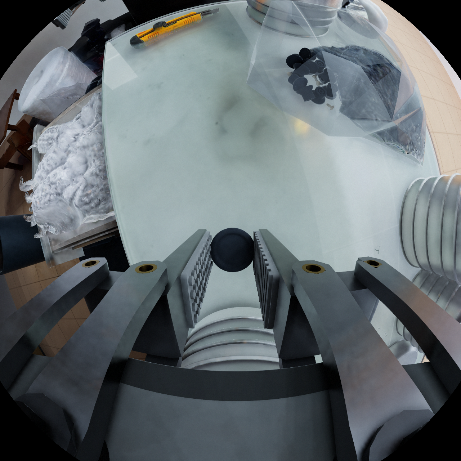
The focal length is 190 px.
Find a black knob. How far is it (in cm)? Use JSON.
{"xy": [224, 254], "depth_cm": 10.3}
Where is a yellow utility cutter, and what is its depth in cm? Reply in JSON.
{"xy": [170, 28], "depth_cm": 17.2}
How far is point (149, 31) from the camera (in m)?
0.171
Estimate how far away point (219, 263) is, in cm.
10.3
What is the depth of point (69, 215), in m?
0.289
